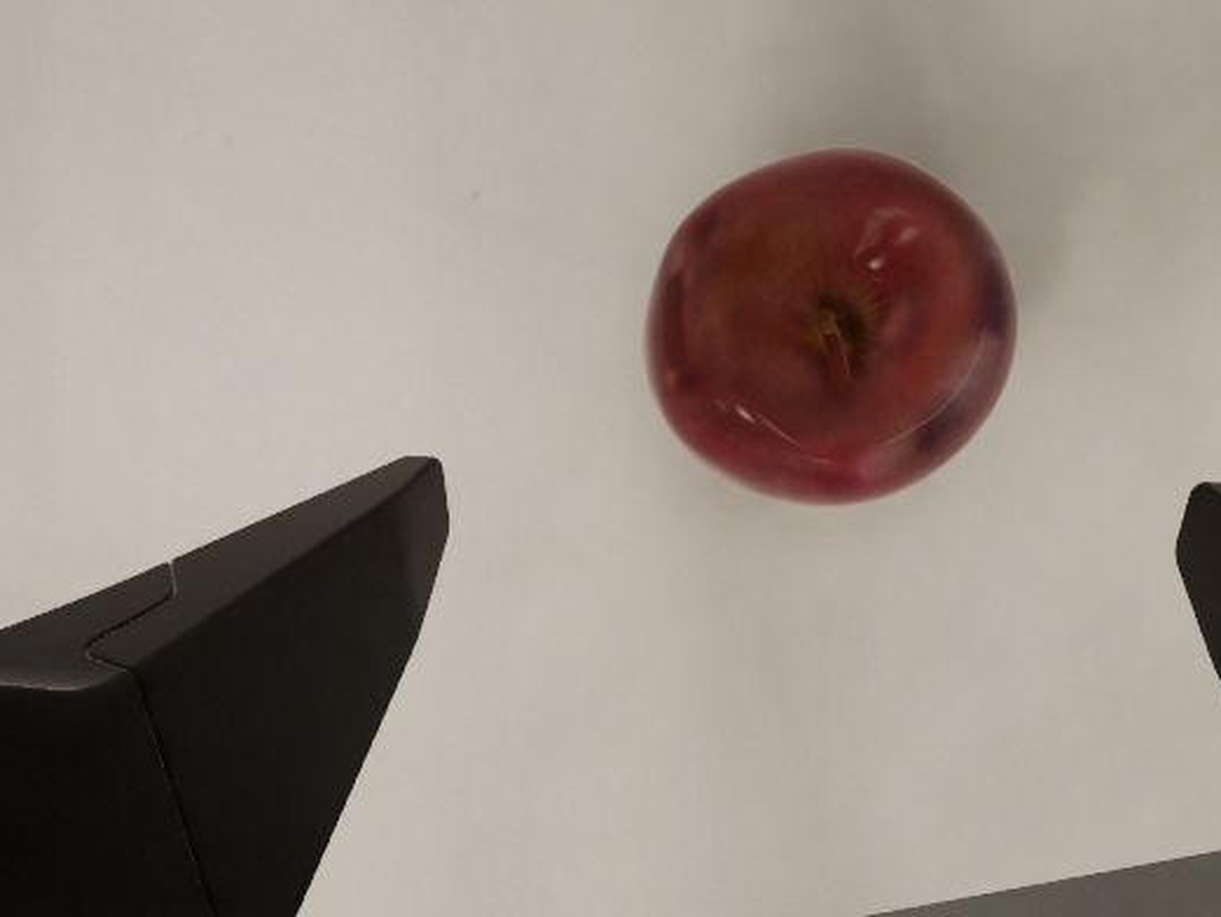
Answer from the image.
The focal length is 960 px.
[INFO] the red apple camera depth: 19 centimetres
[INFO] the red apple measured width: 7 centimetres
